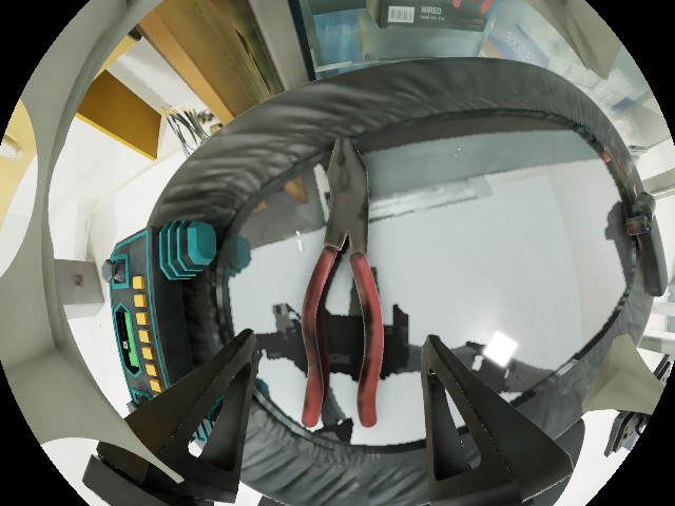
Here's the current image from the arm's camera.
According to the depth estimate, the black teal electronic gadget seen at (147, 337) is 11.8 cm from the camera.
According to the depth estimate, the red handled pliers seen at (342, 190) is 14.9 cm from the camera.
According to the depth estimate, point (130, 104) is 48.9 cm from the camera.
